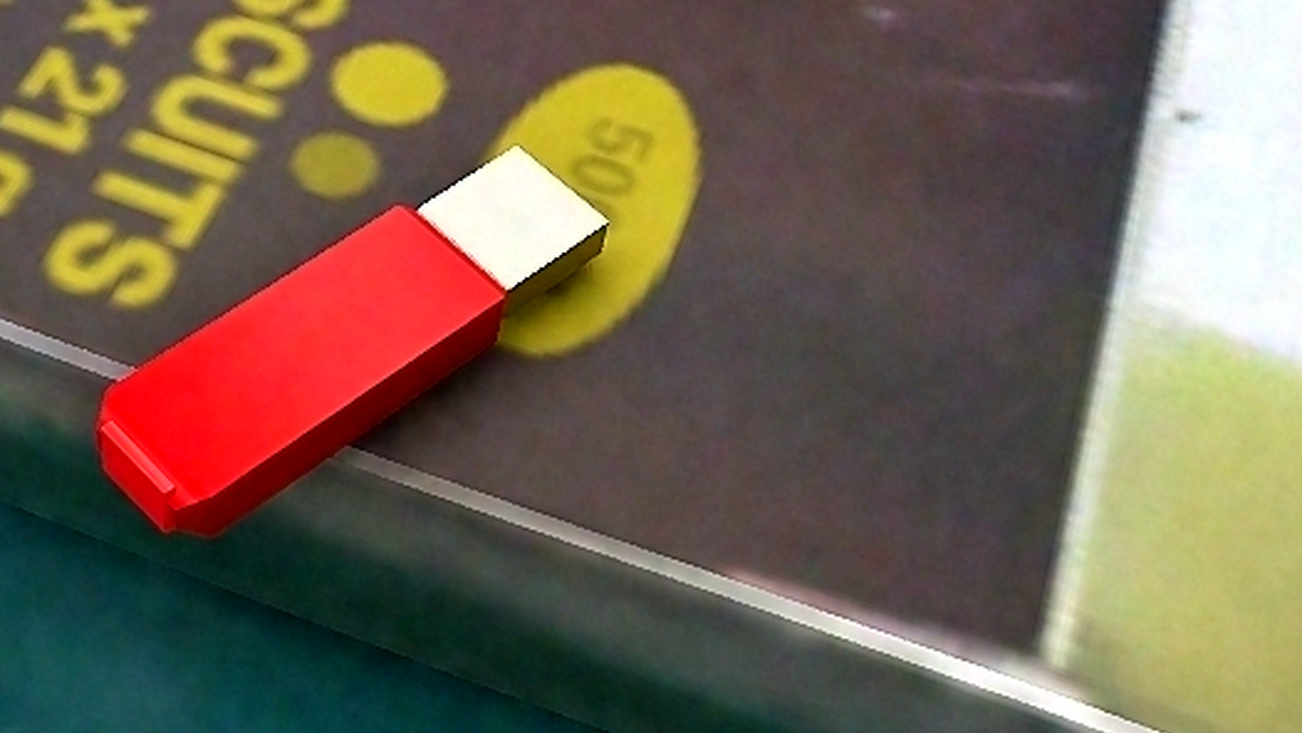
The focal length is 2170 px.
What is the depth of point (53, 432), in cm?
19.5
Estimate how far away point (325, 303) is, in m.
0.185
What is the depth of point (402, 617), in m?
0.196
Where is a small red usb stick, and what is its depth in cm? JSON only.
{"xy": [434, 305], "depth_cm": 18.6}
